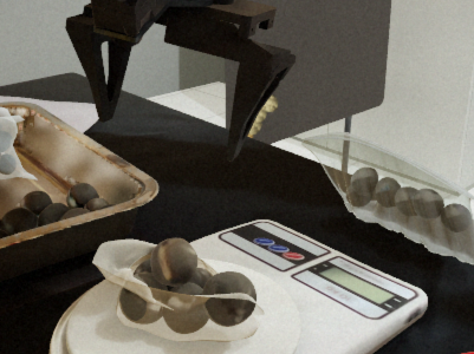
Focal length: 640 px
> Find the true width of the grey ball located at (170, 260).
26 millimeters.
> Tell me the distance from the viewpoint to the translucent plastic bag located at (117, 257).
401 millimeters.
